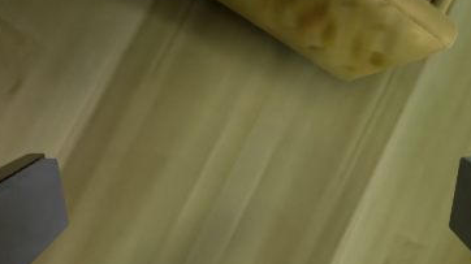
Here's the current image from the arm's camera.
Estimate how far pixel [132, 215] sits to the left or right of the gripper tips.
5.6 centimetres left
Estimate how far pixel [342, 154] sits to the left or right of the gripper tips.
4.5 centimetres right
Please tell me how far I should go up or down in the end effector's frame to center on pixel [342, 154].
2.7 centimetres down
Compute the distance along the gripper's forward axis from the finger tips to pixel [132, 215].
7.5 centimetres
